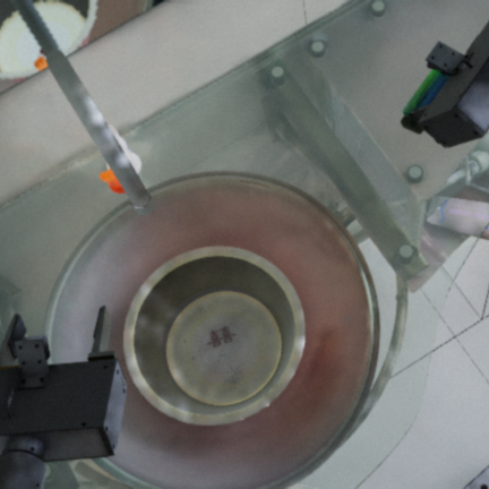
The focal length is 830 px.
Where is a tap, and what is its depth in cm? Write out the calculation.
Pixel: (126, 166)
Edge pixels: (48, 53), (153, 209)
Apparent size = √((153 - 48)² + (209 - 53)²) = 188 px
Real size ≈ 17.8 cm
Depth = focal length · real size / apparent size = 830 · 17.8 / 188 = 78.6 cm
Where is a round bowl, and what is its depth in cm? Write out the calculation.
Pixel: (145, 328)
Edge pixels: (148, 401), (279, 270)
Apparent size = √((279 - 148)² + (401 - 270)²) = 185 px
Real size ≈ 22.7 cm
Depth = focal length · real size / apparent size = 830 · 22.7 / 185 = 101.8 cm
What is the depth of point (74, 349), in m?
1.044
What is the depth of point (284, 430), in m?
1.020
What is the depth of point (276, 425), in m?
1.034
